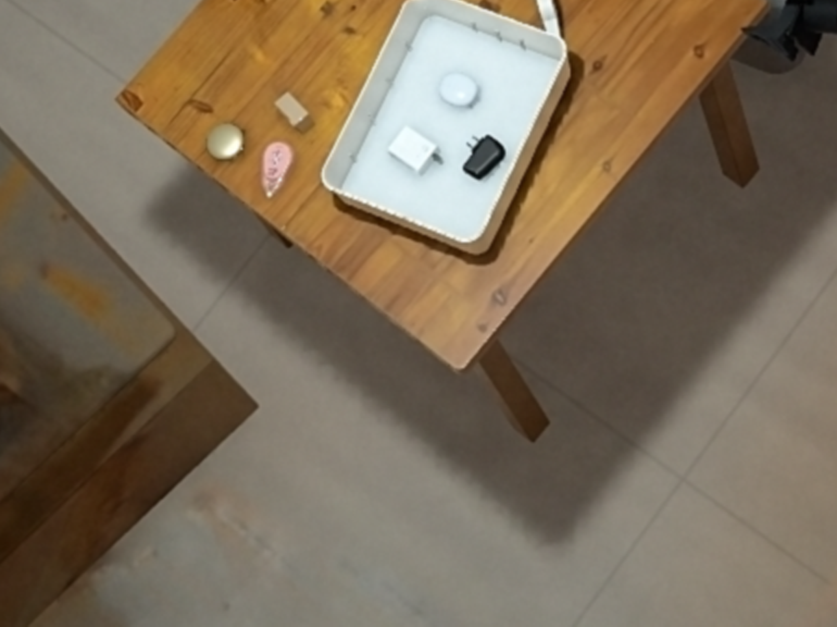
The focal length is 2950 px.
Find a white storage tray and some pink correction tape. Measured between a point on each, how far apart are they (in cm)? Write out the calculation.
White storage tray: at (523, 56), depth ≈ 414.8 cm
Pink correction tape: at (278, 169), depth ≈ 414.5 cm
Offset in the image plane ≈ 37.8 cm
Depth offset = 414.8 − 414.5 = 0.3 cm
Straight-line distance = √(offset in the image plane² + depth offset²) = √(37.8² + 0.3²) = 37.8 cm
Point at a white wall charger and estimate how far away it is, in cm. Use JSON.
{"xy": [406, 148], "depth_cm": 410.0}
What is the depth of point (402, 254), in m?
4.078
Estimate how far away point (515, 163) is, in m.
4.012
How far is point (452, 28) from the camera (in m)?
4.185
